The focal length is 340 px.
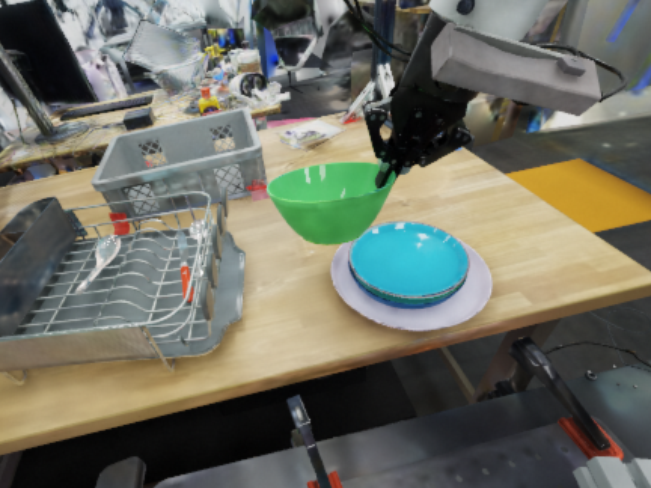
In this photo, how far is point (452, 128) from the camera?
1.340 feet

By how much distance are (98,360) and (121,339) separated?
68mm

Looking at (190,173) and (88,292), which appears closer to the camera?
(88,292)

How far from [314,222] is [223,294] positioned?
252 millimetres

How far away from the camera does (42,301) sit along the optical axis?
52.3cm

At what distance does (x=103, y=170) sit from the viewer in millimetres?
737

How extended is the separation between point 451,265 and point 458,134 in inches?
9.01

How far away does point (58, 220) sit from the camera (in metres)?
0.574

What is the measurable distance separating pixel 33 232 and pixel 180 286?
265 millimetres

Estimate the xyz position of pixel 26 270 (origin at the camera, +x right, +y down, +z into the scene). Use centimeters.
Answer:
(-49.4, 4.4, 48.2)

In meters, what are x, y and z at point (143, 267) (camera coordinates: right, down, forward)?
(-0.350, 0.046, 0.598)

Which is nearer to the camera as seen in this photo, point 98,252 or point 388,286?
point 388,286

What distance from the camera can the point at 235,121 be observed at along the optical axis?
3.192 feet

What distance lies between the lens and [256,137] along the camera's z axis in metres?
0.799

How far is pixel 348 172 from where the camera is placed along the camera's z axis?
498 millimetres

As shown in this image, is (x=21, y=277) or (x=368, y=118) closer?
(x=368, y=118)

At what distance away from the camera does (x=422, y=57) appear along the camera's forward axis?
1.124 ft
